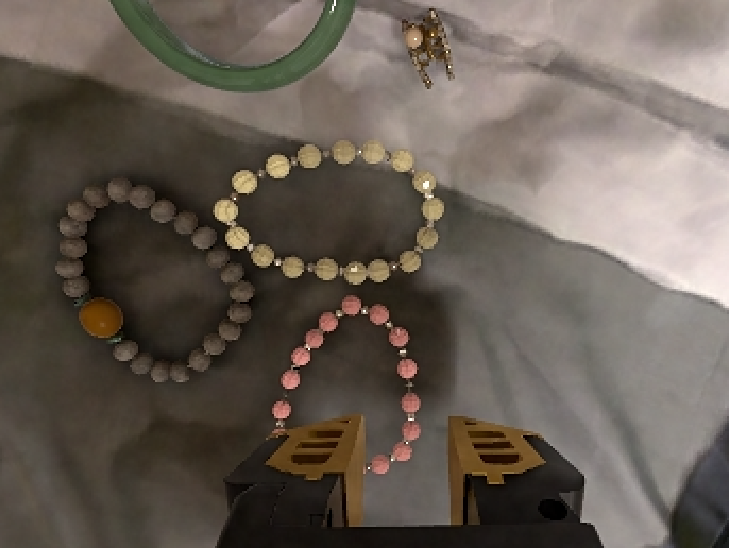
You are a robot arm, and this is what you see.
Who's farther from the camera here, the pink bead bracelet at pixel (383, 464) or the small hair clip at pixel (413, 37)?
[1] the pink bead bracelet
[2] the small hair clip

[1]

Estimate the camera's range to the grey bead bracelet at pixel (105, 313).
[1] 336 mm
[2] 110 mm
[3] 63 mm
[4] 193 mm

[4]

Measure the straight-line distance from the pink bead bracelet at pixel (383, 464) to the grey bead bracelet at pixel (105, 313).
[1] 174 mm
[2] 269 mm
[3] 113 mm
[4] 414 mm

[3]

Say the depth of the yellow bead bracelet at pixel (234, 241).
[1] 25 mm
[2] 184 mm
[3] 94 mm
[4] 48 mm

[2]

